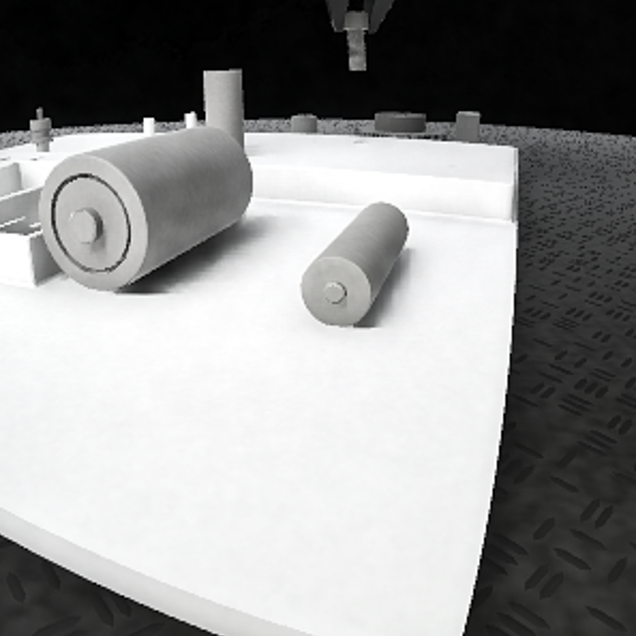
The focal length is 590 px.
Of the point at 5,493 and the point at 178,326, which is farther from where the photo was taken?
the point at 178,326

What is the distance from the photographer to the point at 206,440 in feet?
0.268

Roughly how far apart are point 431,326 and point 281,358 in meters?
0.033

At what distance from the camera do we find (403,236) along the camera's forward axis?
0.484 ft

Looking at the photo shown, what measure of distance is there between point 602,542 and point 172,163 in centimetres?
11.9

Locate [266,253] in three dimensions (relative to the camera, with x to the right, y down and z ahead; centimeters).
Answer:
(-1.4, -1.7, 16.0)

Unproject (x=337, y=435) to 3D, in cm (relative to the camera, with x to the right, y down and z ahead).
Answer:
(0.3, 1.7, 8.4)

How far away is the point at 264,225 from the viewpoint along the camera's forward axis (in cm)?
18.7

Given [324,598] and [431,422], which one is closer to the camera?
[324,598]

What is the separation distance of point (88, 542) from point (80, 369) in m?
0.044

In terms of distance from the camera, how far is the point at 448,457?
0.079m

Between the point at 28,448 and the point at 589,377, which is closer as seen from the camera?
the point at 28,448

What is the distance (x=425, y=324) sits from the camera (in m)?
0.119

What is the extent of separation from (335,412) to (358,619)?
0.127ft

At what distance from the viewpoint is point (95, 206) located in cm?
12.4

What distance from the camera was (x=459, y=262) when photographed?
15.5 cm

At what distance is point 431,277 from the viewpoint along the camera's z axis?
14.4 centimetres
